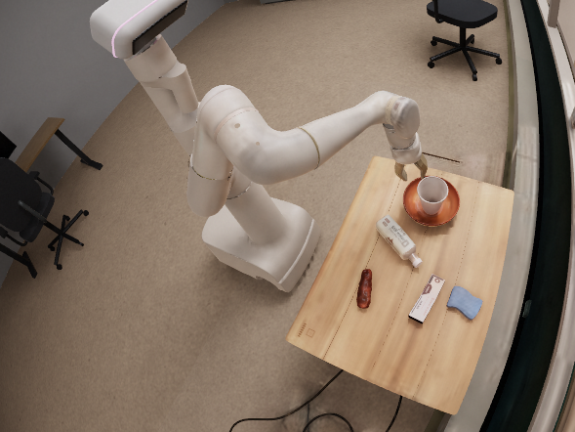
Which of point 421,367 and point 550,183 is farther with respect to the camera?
point 550,183

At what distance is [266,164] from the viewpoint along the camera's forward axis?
0.523m

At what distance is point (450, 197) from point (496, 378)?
64.8 cm

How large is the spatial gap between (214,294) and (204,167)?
3.816 ft

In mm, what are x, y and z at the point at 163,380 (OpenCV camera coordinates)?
(-714, 943, 1503)

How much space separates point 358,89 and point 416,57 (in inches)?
24.78

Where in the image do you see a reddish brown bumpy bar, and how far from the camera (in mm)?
(364,288), 945 mm

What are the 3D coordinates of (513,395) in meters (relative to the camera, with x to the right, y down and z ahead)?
(0.633, 0.506, 0.598)

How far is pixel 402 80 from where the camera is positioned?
6.757 ft

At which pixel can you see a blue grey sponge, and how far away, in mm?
(458, 297), 831 mm

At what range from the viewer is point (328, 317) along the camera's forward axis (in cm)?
97.0

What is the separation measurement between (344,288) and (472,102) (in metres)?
1.661

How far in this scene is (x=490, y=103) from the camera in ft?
5.560

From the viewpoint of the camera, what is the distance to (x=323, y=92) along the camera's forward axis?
2264 mm

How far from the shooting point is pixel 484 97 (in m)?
1.735

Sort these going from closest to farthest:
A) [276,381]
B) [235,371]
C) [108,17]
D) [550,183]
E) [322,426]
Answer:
1. [108,17]
2. [550,183]
3. [322,426]
4. [276,381]
5. [235,371]

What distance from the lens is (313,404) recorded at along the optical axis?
121.9 cm

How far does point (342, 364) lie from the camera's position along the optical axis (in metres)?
0.876

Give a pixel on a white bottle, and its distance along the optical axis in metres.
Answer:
(395, 236), 0.976 metres

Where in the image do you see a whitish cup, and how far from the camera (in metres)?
[433, 194], 1.004 metres

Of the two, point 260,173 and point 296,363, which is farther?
point 296,363
